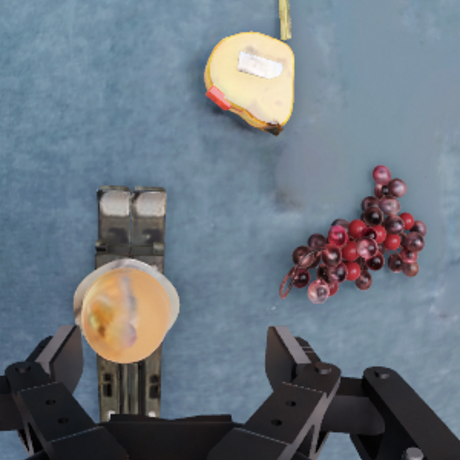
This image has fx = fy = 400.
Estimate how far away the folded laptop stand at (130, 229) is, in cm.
32.8
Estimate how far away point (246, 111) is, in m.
0.28
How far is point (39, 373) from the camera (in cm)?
11.1
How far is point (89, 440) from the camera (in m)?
0.07
